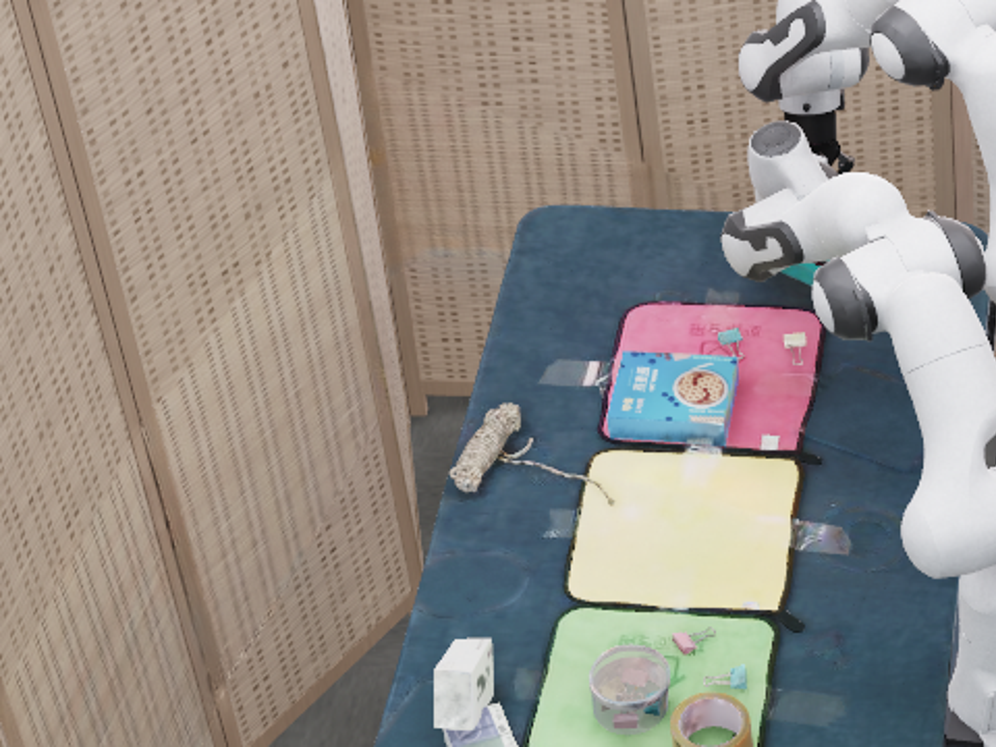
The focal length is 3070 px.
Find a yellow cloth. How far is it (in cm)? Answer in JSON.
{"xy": [725, 528], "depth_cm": 413.6}
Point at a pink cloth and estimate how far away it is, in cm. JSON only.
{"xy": [783, 418], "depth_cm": 428.4}
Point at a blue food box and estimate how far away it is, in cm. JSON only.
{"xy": [677, 411], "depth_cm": 425.0}
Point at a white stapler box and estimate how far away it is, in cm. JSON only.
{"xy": [463, 660], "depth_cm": 385.6}
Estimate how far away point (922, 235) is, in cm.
375.2
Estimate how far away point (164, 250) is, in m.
4.183
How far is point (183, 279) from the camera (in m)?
4.240
